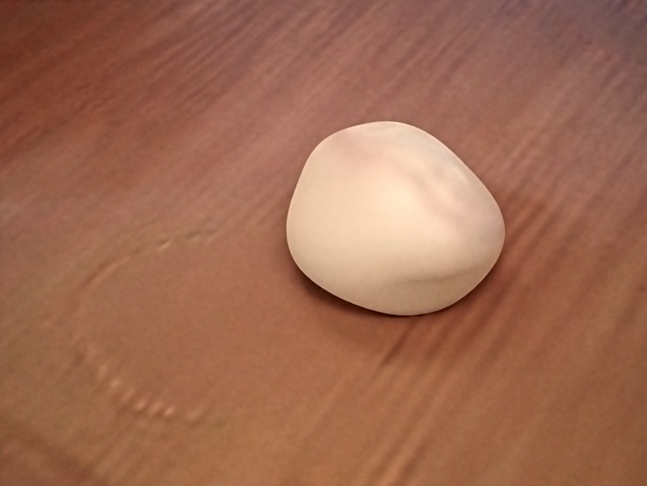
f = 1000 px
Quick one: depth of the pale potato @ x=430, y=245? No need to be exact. 22 centimeters, roughly.
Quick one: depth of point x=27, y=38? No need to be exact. 35 centimeters, roughly.
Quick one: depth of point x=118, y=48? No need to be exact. 34 centimeters, roughly.
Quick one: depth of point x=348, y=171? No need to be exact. 23 centimeters, roughly.
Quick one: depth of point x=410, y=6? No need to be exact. 34 centimeters, roughly.
